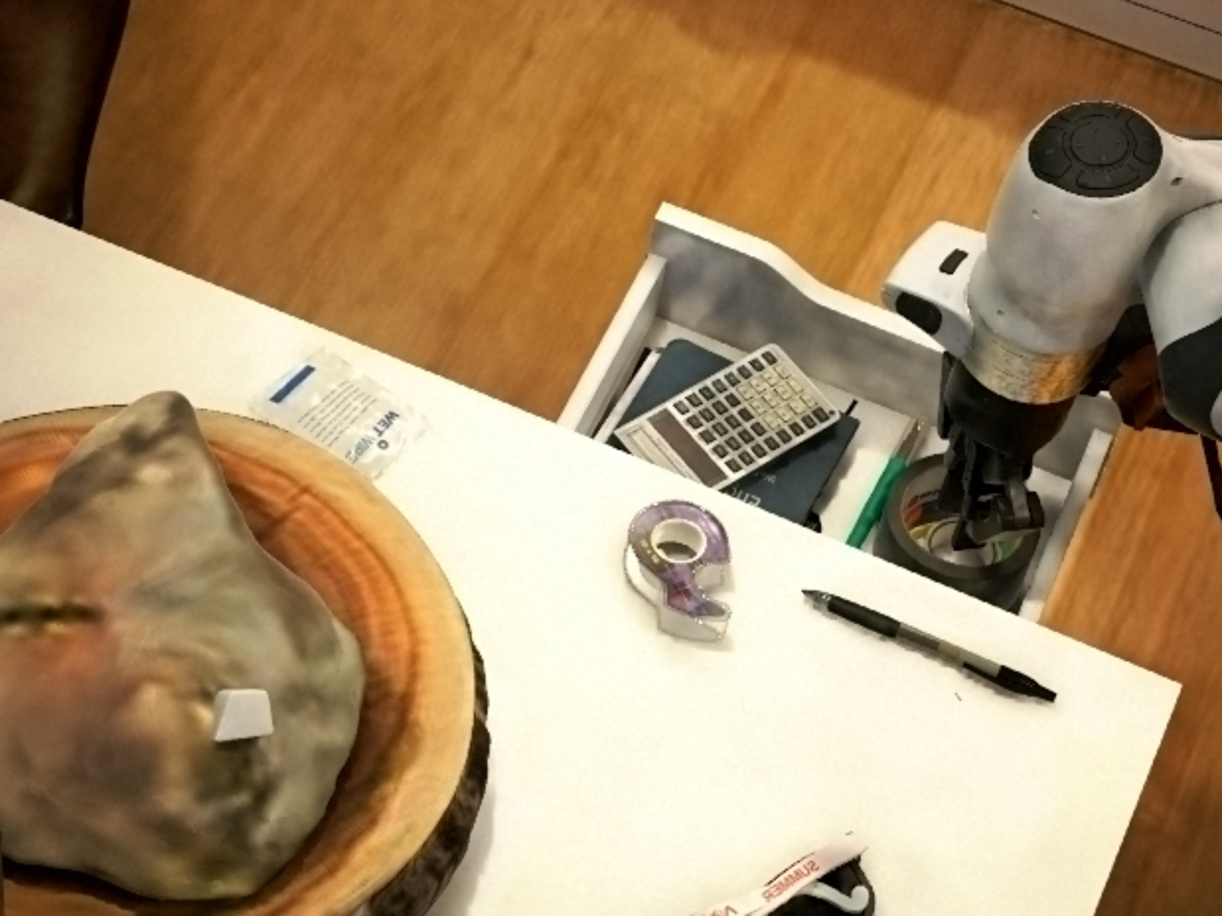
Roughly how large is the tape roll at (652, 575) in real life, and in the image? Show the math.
Actual size ≈ 7.6 cm
Opposite edges: (678, 499), (678, 639)
Size in pixels = 639 − 499 = 140 px
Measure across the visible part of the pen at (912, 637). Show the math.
Actual size ≈ 14.4 cm
Opposite edges: (801, 590), (1054, 698)
Size in pixels = √((1054 − 801)² + (698 − 590)²) = 275 px
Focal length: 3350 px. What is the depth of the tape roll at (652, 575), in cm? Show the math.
Distance from the camera = focal length × actual size / size in pixels = 3350 × 7.6 / 140 = 181.9 cm
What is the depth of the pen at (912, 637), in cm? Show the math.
Distance from the camera = focal length × actual size / size in pixels = 3350 × 14.4 / 275 = 175.4 cm
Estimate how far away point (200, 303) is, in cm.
183.1
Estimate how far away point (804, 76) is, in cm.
303.8
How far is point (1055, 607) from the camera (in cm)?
272.5
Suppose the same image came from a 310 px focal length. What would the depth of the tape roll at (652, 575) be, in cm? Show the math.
Distance from the camera = focal length × actual size / size in pixels = 310 × 7.6 / 140 = 16.8 cm
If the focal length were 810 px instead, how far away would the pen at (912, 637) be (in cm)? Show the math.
Distance from the camera = focal length × actual size / size in pixels = 810 × 14.4 / 275 = 42.4 cm
